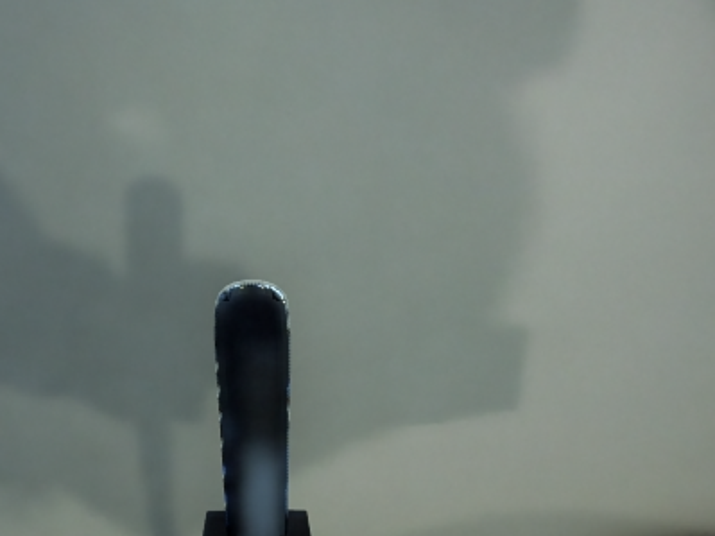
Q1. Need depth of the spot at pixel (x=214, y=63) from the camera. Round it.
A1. 0.14 metres

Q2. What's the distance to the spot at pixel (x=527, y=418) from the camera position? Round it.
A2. 0.20 metres

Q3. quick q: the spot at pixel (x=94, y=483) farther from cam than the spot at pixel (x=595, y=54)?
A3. yep

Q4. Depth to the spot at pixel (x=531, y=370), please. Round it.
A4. 0.19 metres

